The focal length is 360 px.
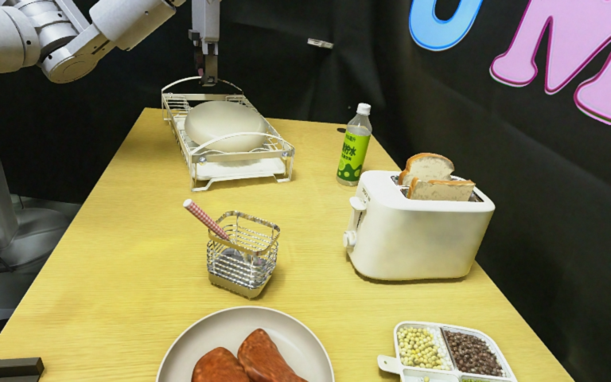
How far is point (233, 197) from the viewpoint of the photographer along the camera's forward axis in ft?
2.723

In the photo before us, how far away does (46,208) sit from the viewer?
185.8cm

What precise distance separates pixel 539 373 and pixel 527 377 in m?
0.024

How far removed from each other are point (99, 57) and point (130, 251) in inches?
16.70

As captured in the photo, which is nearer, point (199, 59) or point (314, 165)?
point (314, 165)

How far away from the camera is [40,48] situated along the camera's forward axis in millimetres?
679

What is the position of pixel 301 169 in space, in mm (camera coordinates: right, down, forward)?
(-10, -58, 1001)

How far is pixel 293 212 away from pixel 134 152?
0.470m

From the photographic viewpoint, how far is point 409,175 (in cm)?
65.0

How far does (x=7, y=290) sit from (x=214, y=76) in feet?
3.919

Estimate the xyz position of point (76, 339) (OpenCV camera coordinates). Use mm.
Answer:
(-303, 197, 479)

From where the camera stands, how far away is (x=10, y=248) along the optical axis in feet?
5.002

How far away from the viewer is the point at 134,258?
0.622 m

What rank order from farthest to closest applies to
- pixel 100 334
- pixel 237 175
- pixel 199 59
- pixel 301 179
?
pixel 199 59 → pixel 301 179 → pixel 237 175 → pixel 100 334

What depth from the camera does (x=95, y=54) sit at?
737 millimetres

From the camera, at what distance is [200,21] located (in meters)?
0.998

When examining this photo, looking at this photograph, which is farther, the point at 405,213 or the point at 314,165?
the point at 314,165
